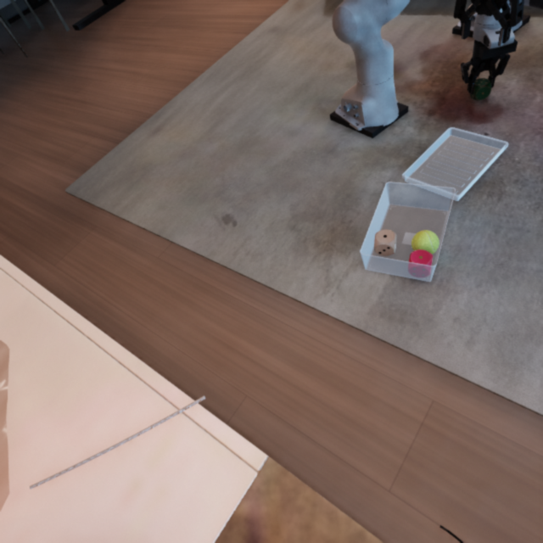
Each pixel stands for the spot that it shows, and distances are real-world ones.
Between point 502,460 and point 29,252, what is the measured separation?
1510 millimetres

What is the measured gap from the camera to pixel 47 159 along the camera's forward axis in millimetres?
1797

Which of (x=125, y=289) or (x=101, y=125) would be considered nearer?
(x=125, y=289)

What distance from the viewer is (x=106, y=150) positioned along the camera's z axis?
1715mm

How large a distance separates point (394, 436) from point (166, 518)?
1.656 feet

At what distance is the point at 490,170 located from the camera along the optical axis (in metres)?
1.099

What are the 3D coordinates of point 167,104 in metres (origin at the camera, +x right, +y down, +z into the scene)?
(-0.476, -0.763, 1.815)

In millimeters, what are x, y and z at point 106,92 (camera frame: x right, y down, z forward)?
(-871, -947, 2093)

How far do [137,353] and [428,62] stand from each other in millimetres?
1452

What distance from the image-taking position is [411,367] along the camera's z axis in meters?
0.835

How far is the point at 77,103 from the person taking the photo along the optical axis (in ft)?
6.887

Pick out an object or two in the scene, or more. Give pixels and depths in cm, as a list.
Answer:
- shallow rectangular container (437, 163): 116.2 cm
- yellow green tennis ball (427, 242): 93.5 cm
- wooden beige die (386, 240): 97.6 cm

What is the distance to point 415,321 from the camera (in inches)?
34.86

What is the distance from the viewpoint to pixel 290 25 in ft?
6.585

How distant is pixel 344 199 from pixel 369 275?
286mm

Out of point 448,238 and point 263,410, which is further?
point 448,238

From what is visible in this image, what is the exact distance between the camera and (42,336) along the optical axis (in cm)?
59.2

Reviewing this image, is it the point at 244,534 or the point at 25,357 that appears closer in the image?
the point at 244,534
